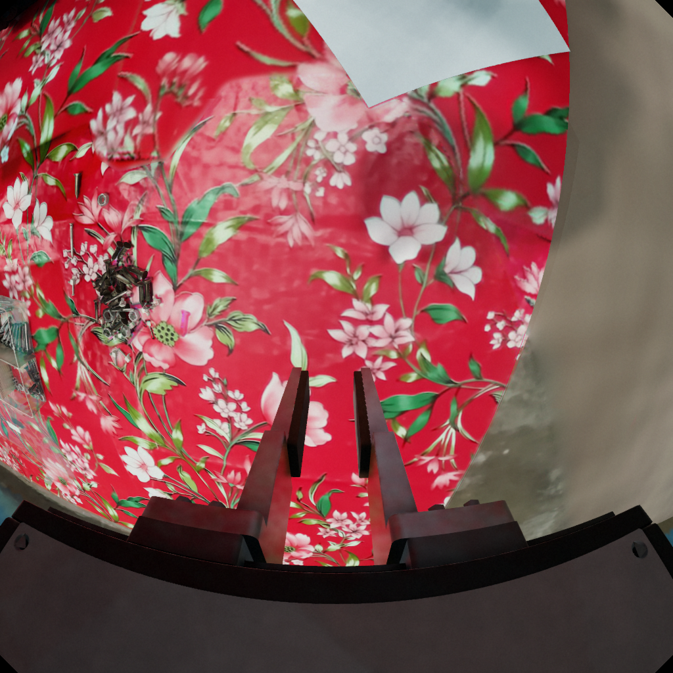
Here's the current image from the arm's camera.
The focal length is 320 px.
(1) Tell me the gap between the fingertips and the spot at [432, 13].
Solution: ~28.0 cm
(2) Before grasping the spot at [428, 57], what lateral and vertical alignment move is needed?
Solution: 7.0 cm right and 19.7 cm up
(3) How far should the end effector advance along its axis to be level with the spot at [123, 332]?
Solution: ~11.6 cm
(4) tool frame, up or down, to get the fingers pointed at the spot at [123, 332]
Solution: down
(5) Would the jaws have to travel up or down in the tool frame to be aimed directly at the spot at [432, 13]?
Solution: up
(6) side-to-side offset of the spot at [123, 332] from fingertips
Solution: 19.5 cm left
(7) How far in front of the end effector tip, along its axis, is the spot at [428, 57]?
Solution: ~11.7 cm
